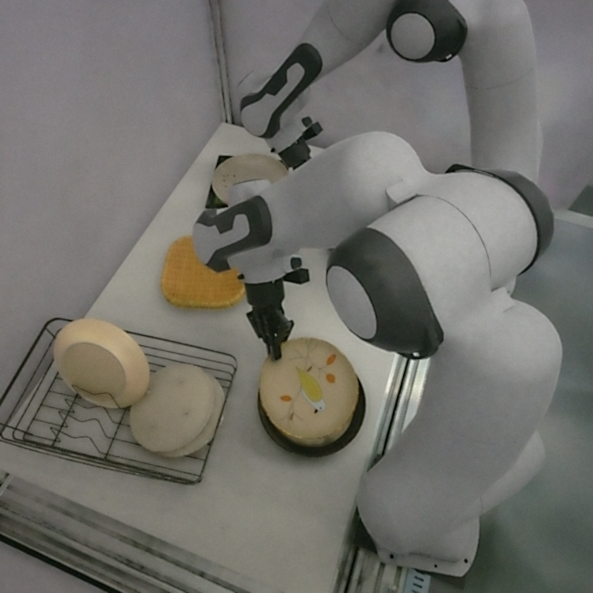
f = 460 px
Q: Which sits closer to the camera, the dark wire dish rack @ (32, 442) or pixel (584, 89), in this frame? Answer in a sentence.
A: The dark wire dish rack @ (32, 442) is the nearer one.
Q: Which sits closer to the camera, pixel (180, 283) or the cream bird plate @ (299, 395), in this frame? Answer in a sentence.
A: The cream bird plate @ (299, 395) is the nearer one.
Q: Which sits closer to the camera, pixel (343, 282) or pixel (389, 455), in this frame? Answer in a sentence.
A: Pixel (343, 282) is the nearer one.
Q: Which sits closer to the camera, pixel (499, 52) or pixel (157, 396), in this frame? Answer in a sentence.
A: Pixel (499, 52) is the nearer one.
Q: what depth is pixel (377, 41) at
Give it in inches. Tell me briefly.
A: Maybe 43.7 inches.
Q: In the actual world, pixel (157, 396) is how far from the cream bird plate @ (299, 395)? Give it in inches. Answer in a sentence.
A: It comes to 11.1 inches.
